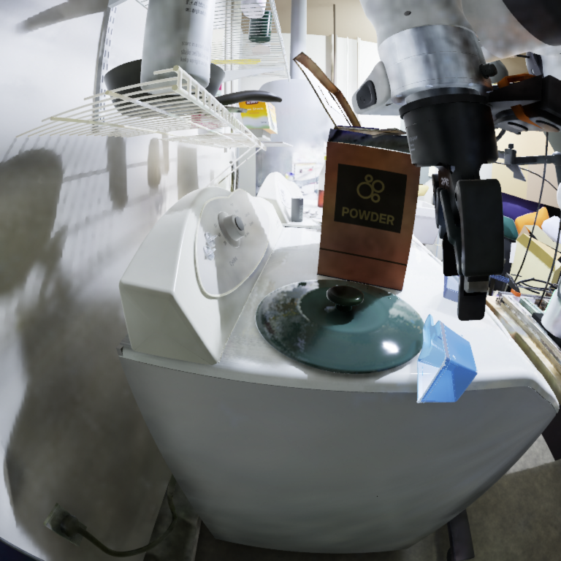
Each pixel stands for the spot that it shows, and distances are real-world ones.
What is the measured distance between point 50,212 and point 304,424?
532mm

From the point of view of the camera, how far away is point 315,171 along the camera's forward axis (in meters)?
1.75

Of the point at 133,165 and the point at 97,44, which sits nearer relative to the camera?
the point at 97,44

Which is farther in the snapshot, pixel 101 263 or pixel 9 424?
pixel 101 263

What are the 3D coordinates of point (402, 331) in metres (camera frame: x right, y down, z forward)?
(0.158, 0.066, 0.337)

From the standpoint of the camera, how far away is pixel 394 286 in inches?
18.79

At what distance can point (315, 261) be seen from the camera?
60.5cm

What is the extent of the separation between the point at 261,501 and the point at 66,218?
675mm

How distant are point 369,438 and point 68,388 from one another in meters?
0.55

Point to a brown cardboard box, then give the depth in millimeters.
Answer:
(372, 212), 450 millimeters

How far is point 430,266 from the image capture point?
604mm

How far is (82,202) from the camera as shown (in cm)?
45.4

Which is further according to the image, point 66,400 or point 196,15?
point 66,400

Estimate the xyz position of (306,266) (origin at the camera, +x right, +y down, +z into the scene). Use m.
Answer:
(0.053, -0.028, 0.571)

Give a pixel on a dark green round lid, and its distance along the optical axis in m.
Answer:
(341, 345), 0.311 m

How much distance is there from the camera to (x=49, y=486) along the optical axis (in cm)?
29.3

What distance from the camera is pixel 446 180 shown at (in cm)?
18.2

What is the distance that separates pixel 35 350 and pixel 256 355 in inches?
15.54

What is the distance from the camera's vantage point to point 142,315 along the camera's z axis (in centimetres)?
28.5
